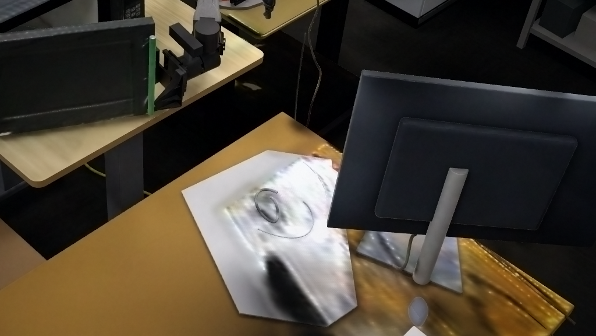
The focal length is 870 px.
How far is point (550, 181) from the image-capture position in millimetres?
1655

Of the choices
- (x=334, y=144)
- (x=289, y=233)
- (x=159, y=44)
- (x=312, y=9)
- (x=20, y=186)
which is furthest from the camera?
(x=334, y=144)

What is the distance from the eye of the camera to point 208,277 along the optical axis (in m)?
1.809

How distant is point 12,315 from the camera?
5.546 ft

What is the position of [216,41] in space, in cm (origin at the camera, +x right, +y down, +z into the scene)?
(-18.2, -28.3, 196.1)

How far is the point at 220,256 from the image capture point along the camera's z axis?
184.5 cm

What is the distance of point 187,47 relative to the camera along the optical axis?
190.6cm

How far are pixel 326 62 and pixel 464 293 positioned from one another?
161.0 centimetres

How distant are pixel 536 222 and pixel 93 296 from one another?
894mm

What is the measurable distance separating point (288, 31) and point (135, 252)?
6.858 ft

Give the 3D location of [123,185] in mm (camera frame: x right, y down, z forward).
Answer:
(-449, 46, 2244)

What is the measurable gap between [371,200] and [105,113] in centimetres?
63.0

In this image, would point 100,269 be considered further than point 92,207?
No

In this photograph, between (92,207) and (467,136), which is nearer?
(467,136)

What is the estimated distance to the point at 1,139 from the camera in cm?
188.0

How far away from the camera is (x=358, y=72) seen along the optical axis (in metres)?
3.608

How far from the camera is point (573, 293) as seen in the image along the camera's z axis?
9.452 ft
